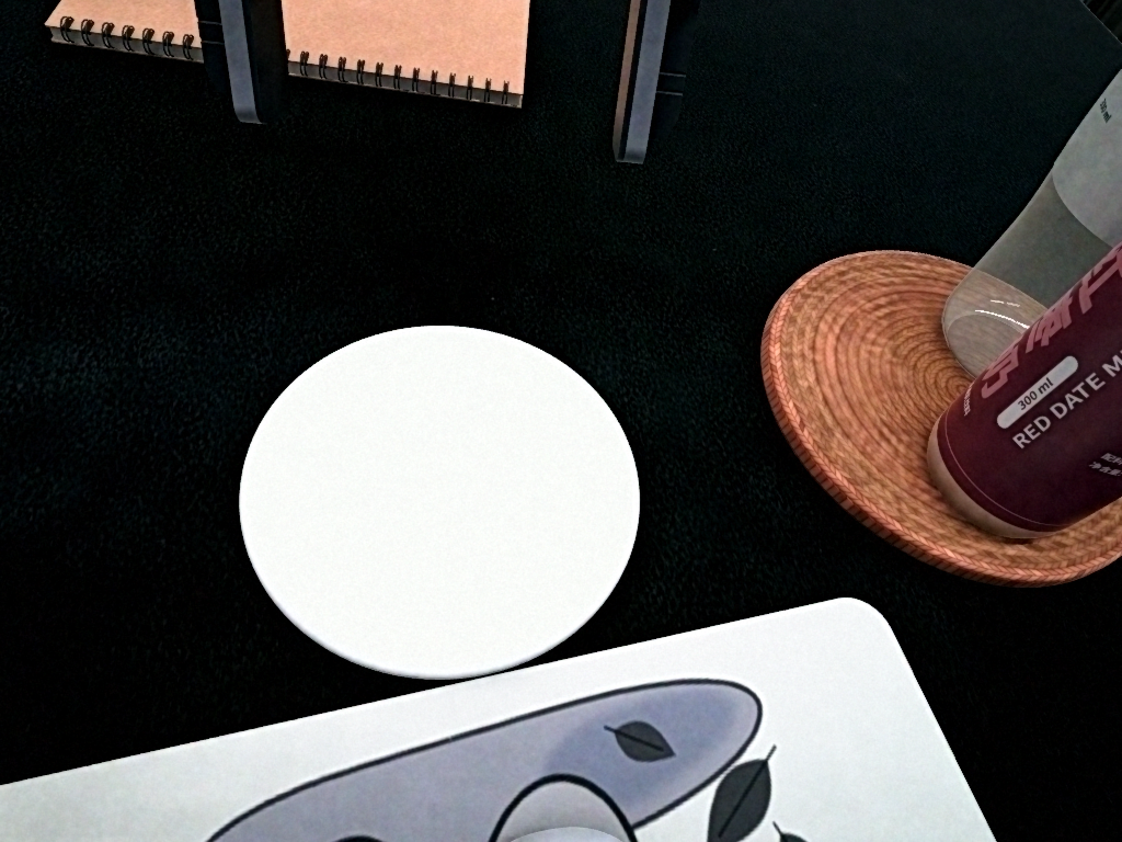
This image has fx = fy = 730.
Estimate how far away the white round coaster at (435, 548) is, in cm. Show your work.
Real span ≈ 12.3 cm
Edges: (238, 502), (639, 502)
Span in the image = 639 - 238 = 401 px
Distance = focal length · real span / span in the image = 730 · 12.3 / 401 = 22.4 cm
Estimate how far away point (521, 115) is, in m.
0.36
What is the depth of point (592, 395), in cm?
26.1
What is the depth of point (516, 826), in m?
0.19
